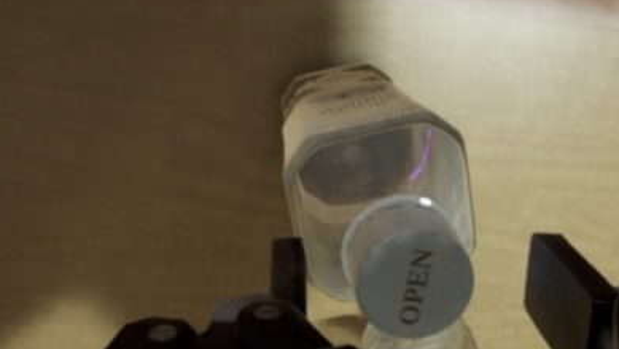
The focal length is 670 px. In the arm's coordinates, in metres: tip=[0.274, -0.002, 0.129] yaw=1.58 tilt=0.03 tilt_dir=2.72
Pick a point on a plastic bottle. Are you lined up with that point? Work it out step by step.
Plastic bottle: pixel (331, 153)
Where the gripper would land: (343, 120)
Gap right in the image ~ -0.018 m
Gap up in the image ~ 0.020 m (measured parallel to the ground, though from here the point appears below the landing spot)
Image right, in the arm's axes = (cos(yaw), sin(yaw)) = (cos(1.58), sin(1.58)) = (-0.009, 1.000)
Image up, in the arm's axes = (-sin(yaw), cos(yaw)) = (-1.000, -0.009)
Move = gap right * image right + gap up * image up = -0.018 * (-0.009, 1.000) + 0.020 * (-1.000, -0.009) = (-0.020, -0.018) m
New position = tip + move = (0.274, -0.002) + (-0.020, -0.018) = (0.254, -0.020) m
Distance to move = sqrt((-0.020)**2 + (-0.018)**2) = 0.027 m
Lined up (within 0.02 m)? 0.027 >= 0.02, so no
